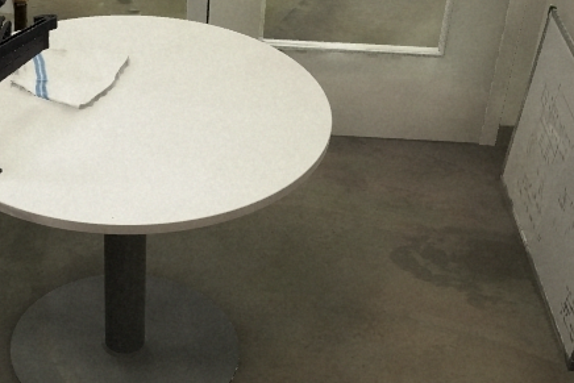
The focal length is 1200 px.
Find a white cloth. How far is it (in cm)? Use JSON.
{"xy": [74, 88], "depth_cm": 267.7}
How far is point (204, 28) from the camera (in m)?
2.963
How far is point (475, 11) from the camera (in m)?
3.634
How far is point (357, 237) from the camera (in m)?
3.466
